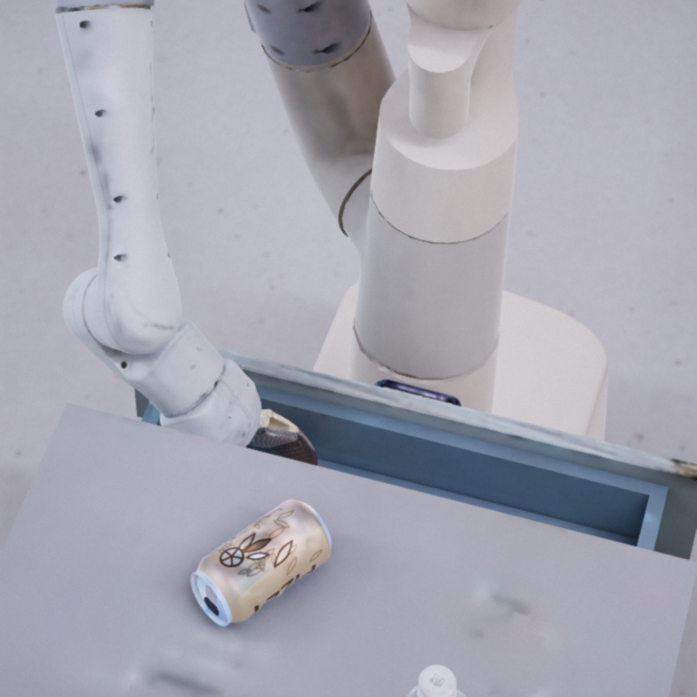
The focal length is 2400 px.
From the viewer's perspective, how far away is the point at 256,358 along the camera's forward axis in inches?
93.77

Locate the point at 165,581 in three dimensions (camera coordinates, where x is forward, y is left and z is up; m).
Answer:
(2.087, 0.159, -0.202)

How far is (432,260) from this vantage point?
2.336m

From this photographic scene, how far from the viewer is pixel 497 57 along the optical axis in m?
2.217

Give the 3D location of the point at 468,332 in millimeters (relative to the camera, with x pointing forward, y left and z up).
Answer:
(2434, -122, 16)

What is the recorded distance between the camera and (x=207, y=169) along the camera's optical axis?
3.540 meters

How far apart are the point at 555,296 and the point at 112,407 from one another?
653 millimetres

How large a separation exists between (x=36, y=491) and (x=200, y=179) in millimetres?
1440

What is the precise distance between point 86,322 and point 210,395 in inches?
5.33

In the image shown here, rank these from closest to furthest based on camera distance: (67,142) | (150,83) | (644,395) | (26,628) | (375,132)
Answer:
(26,628)
(150,83)
(375,132)
(644,395)
(67,142)

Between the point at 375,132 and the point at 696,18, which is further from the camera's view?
the point at 696,18

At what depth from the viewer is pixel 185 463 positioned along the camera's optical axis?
7.098ft

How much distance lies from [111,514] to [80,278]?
25.3 centimetres

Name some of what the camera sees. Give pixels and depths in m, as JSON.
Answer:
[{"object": "gold drink can", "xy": [292, 530], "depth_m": 2.050}]

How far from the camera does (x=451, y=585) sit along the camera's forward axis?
209.7 centimetres

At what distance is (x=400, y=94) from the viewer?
227.6 centimetres

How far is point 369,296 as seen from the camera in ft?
7.985

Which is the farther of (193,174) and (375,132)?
(193,174)
